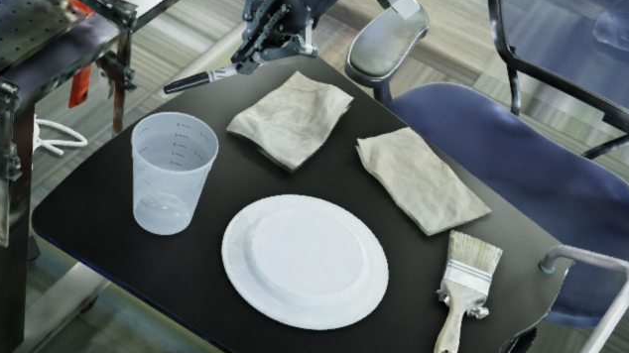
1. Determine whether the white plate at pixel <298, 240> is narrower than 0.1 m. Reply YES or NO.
NO
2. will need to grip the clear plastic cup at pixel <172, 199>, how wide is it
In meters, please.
0.081
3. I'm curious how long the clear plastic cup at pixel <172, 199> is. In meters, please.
0.134
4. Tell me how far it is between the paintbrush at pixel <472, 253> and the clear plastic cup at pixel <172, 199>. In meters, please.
0.361
